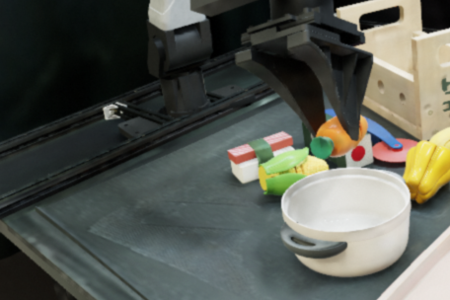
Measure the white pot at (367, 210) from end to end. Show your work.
Actual size ~ 10.8 cm
Opposite edges: (285, 222), (409, 222)
Size in pixels = 409 - 285 = 124 px
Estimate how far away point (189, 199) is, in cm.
79.2
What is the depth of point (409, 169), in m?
0.716
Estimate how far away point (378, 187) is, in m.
0.673
